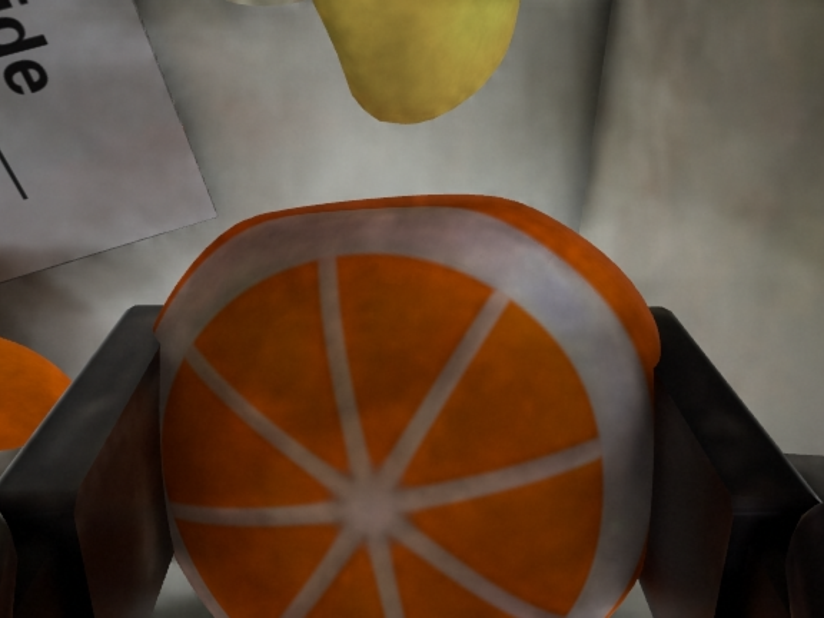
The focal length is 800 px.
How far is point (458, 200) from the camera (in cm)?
7.7
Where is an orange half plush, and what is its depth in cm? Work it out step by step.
Pixel: (288, 461)
Opposite edges: (159, 406), (653, 406)
Apparent span = 653 − 159 = 494 px
Physical span ≈ 4.7 cm
Distance from the camera = focal length × physical span / apparent span = 800 × 4.7 / 494 = 7.6 cm
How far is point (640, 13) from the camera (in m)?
0.156
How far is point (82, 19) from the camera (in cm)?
13.4
